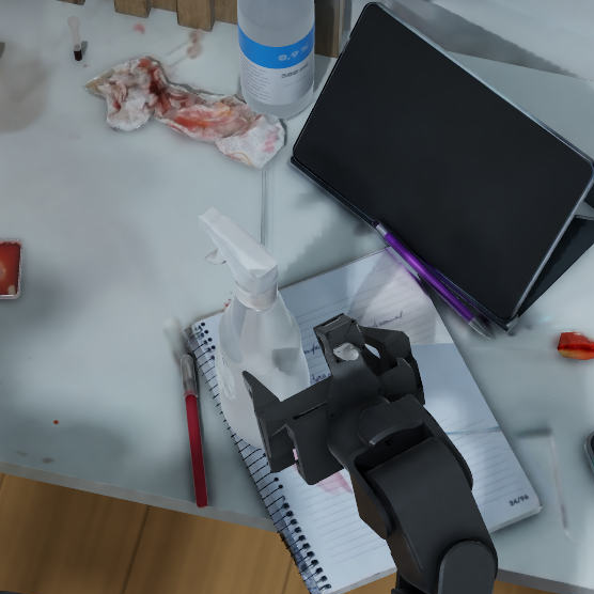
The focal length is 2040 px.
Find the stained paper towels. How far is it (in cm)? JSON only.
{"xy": [246, 138], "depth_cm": 187.4}
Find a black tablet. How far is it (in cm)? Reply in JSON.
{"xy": [446, 163], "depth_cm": 179.7}
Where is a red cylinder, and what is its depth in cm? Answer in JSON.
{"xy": [200, 489], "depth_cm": 172.0}
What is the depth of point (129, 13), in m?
1.949
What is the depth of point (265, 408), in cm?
148.2
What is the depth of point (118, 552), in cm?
254.0
